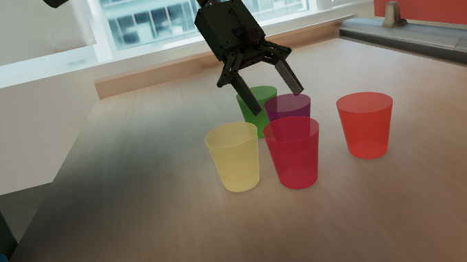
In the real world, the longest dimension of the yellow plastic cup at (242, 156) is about 10.3 cm.
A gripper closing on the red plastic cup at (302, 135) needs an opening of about 6.5 cm.
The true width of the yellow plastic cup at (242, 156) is 6.6 cm.
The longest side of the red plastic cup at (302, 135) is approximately 10.4 cm.
